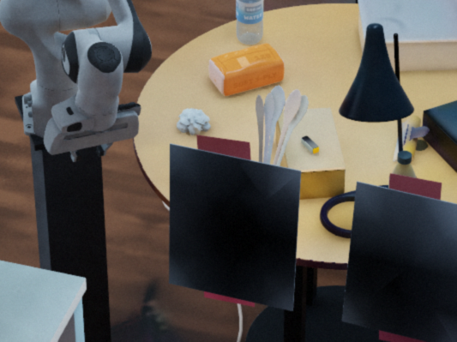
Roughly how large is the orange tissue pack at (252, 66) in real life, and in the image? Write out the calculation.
Real size ~ 18.1 cm
Opposite edges: (210, 78), (282, 59)
Size in pixels = sqrt((282 - 210)**2 + (78 - 59)**2) = 74 px
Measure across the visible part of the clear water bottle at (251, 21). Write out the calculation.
Real size ~ 6.6 cm
Opposite edges: (236, 21), (263, 21)
Size in pixels = 263 - 236 = 27 px
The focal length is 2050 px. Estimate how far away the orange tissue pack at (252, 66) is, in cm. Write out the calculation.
Depth = focal length * real size / size in pixels = 2050 * 18.1 / 74 = 501.4 cm
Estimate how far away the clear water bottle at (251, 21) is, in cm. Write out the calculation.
Depth = focal length * real size / size in pixels = 2050 * 6.6 / 27 = 501.1 cm
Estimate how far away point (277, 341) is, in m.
5.337
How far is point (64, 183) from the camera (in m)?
4.836
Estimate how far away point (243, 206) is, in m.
3.312
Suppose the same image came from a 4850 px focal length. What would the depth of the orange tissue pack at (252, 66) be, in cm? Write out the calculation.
Depth = focal length * real size / size in pixels = 4850 * 18.1 / 74 = 1186.3 cm
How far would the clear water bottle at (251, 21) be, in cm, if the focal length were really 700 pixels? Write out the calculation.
Depth = focal length * real size / size in pixels = 700 * 6.6 / 27 = 171.1 cm
